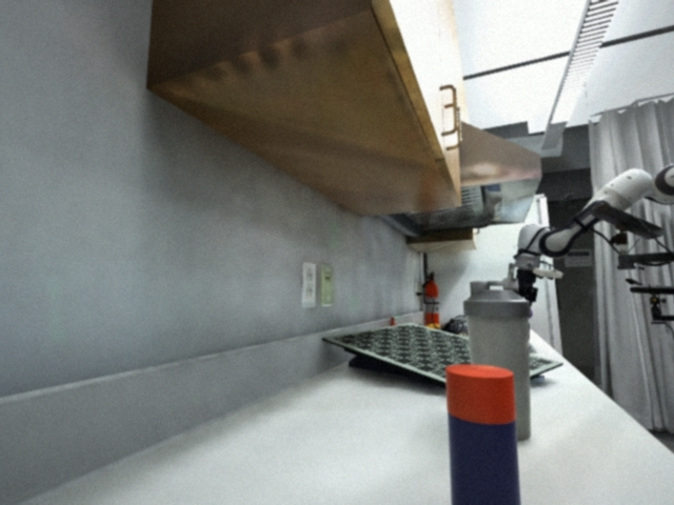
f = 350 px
What's the camera depth reading for the cylindrical canister at (483, 473) (cm)? Round it. Just the number.
Answer: 26
Need to know if the door at (418, 51) is further from the camera than the surface at (295, 35).
Answer: Yes
At what distance from the camera does the flat rectangular board at (405, 348) appear (cm)? Round it. Just the number.
Answer: 87
Need the farther of the surface at (42, 469) and the surface at (447, 462) from the camera.
Answer: surface at (447, 462)
Find the depth of the surface at (381, 500). [cm] Round it. Just the number.
Answer: 34
I want to know how far the surface at (194, 397) is from the camera. [cm] Round it. Just the number.
Answer: 52
Let me know the depth of the surface at (5, 276). [cm] Round it. Just the number.
Answer: 34
